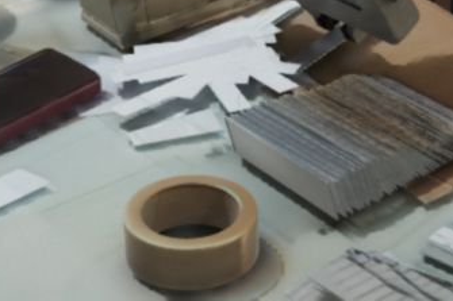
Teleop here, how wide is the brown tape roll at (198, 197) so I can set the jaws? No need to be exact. Best guess: 0.1 m.
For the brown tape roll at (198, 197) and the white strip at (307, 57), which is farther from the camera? Farther: the white strip
